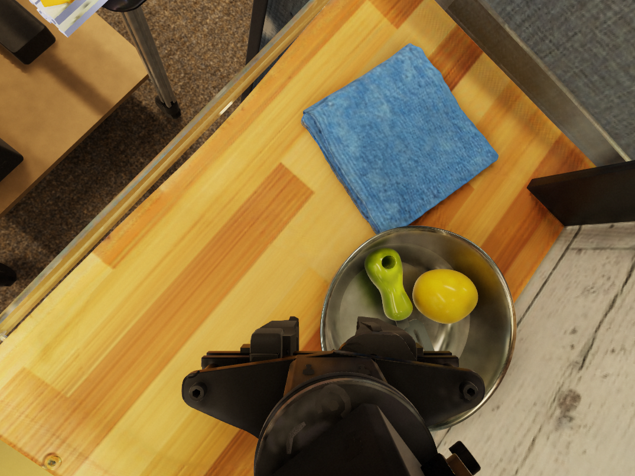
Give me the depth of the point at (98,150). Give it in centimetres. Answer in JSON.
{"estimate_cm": 69.2}
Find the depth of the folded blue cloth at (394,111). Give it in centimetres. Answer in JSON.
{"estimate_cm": 25.0}
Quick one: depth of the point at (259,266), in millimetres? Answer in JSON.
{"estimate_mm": 230}
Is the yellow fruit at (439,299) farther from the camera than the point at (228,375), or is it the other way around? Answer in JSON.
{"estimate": "yellow fruit at (439,299)"}
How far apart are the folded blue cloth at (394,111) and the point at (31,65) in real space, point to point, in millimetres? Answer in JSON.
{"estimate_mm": 568}
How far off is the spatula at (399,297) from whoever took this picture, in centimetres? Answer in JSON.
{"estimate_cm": 22.1}
